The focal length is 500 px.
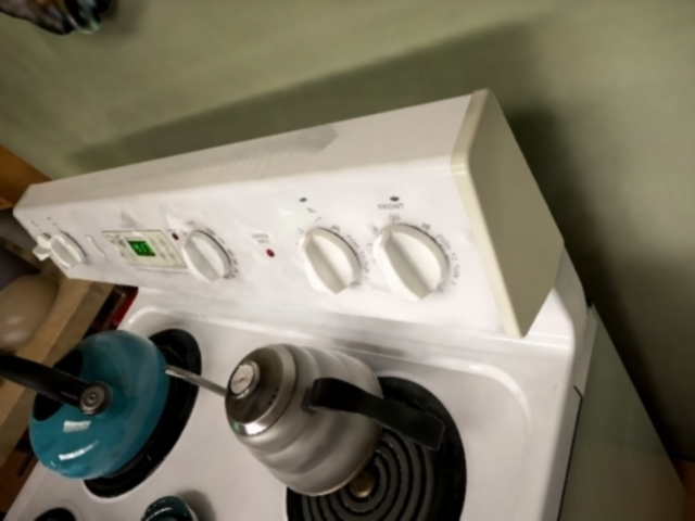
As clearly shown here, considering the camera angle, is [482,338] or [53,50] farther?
[53,50]

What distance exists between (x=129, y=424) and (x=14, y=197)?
55.5cm

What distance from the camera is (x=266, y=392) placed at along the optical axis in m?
0.425

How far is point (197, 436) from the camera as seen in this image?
0.624 metres

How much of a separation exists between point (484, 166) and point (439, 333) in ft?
0.831

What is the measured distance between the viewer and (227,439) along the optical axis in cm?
59.3

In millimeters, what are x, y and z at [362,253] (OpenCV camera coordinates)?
(11, -5, 357)

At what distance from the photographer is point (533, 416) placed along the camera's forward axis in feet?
1.330

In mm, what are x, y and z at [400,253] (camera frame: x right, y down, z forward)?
(33, -4, 314)

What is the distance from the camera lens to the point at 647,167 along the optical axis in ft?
1.301

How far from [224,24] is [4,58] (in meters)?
0.374

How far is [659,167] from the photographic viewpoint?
0.392 metres

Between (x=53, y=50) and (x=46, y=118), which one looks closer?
(x=53, y=50)

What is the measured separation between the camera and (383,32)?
37.5 cm

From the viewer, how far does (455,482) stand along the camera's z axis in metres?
0.413

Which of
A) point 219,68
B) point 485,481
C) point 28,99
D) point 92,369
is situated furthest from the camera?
point 28,99

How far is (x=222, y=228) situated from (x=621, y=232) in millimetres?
377
